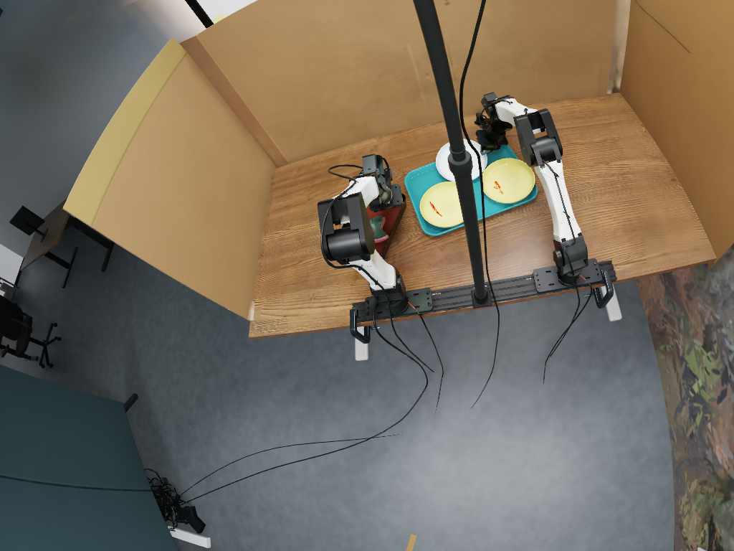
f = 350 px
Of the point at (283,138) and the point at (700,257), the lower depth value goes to the point at (700,257).
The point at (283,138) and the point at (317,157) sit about 0.6 ft from each other.
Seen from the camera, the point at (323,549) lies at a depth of 4.6 ft.
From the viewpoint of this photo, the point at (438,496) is 4.5 ft away.
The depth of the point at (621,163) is 3.2 ft.
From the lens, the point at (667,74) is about 2.3 ft away.
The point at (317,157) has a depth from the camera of 4.9 ft.
